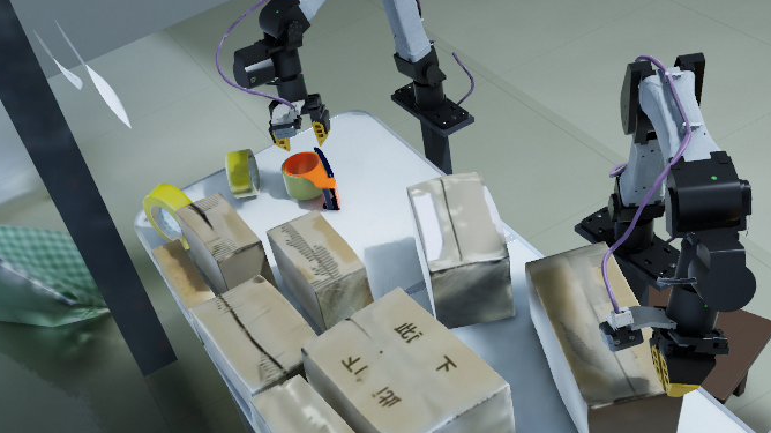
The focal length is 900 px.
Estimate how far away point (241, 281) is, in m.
1.616
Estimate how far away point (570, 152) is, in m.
2.937
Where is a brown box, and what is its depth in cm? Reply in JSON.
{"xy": [341, 288], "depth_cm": 149.1}
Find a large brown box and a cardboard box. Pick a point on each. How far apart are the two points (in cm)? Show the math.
Large brown box: pixel (373, 361), depth ≈ 129.9 cm
Cardboard box: pixel (451, 259), depth ≈ 143.6 cm
Difference across the image ≈ 20.6 cm
Depth difference = 143.6 - 129.9 = 13.7 cm
Distance = √(difference across the image² + depth difference²) = √(20.6² + 13.7²) = 24.7 cm
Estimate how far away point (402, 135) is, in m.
3.208
